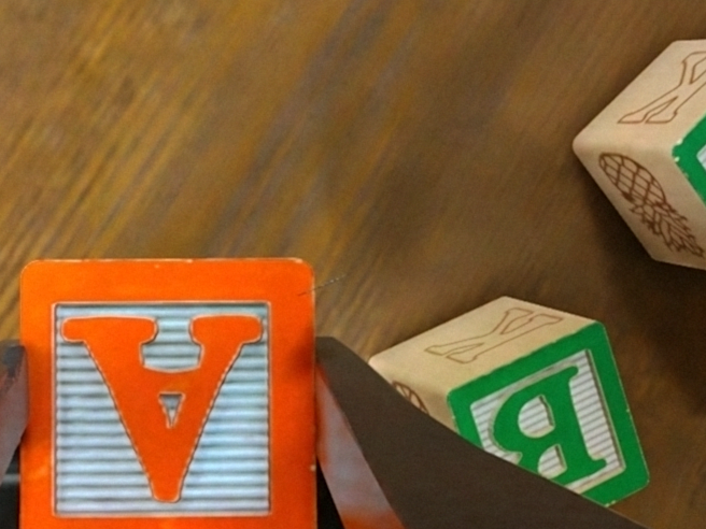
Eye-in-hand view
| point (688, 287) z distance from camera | 29 centimetres. |
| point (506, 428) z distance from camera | 24 centimetres. |
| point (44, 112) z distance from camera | 23 centimetres. |
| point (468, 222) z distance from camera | 27 centimetres. |
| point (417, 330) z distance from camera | 26 centimetres. |
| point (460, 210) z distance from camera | 26 centimetres. |
